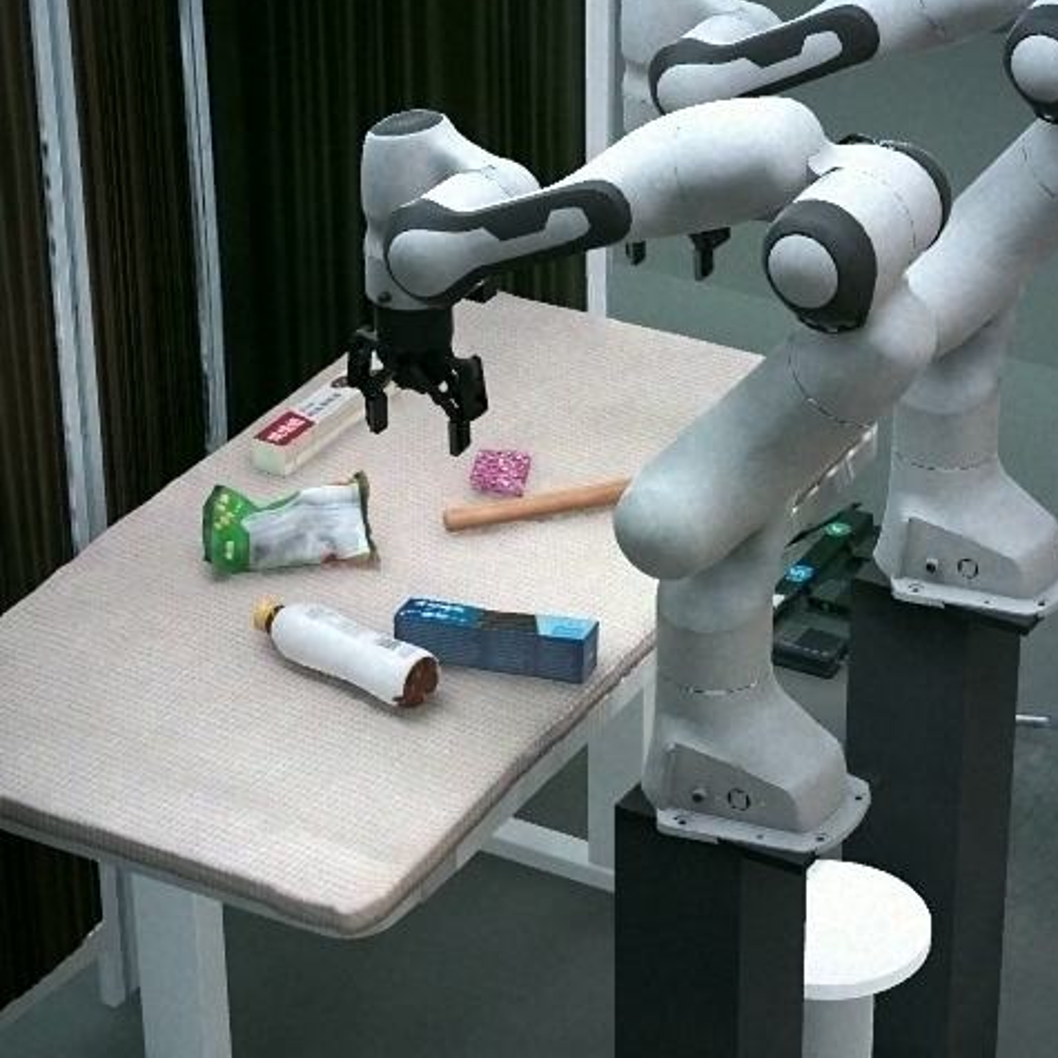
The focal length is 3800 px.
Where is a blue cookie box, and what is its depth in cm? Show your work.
Pixel: (422, 624)
Edges: (394, 628), (596, 653)
Span in pixels = sqrt((596 - 394)^2 + (653 - 628)^2) = 204 px
Physical span: about 20.9 cm
Depth = focal length * physical span / span in pixels = 3800 * 20.9 / 204 = 389.3 cm
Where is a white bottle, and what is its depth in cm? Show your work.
Pixel: (415, 676)
Edges: (340, 677), (362, 626)
Span in pixels = sqrt((362 - 340)^2 + (677 - 626)^2) = 56 px
Physical span: about 5.6 cm
Depth = focal length * physical span / span in pixels = 3800 * 5.6 / 56 = 380.0 cm
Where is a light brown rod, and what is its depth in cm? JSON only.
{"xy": [486, 513], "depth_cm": 412.0}
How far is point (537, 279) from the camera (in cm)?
478.6
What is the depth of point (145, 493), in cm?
444.6
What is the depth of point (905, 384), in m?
3.345
